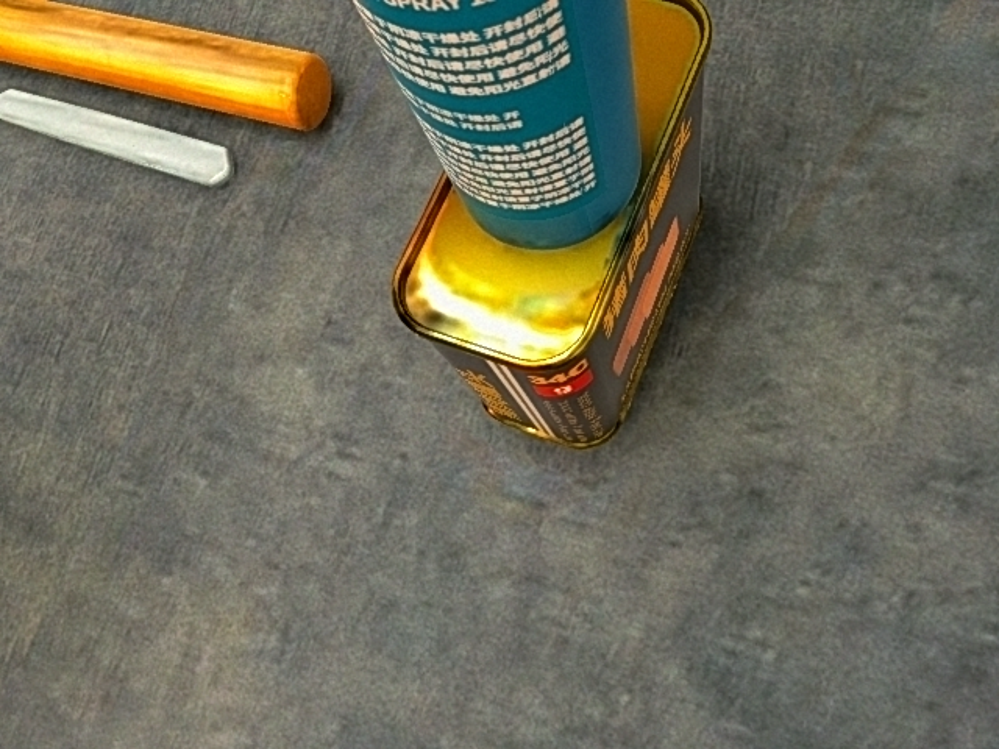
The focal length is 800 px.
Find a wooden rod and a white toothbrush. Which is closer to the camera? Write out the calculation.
Wooden rod: at (266, 80), depth ~ 27.6 cm
White toothbrush: at (38, 110), depth ~ 32.1 cm
Depths: 27.6 < 32.1
Closer to the camera: wooden rod
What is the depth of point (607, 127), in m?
0.140
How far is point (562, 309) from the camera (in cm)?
17.0
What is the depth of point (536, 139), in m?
0.131
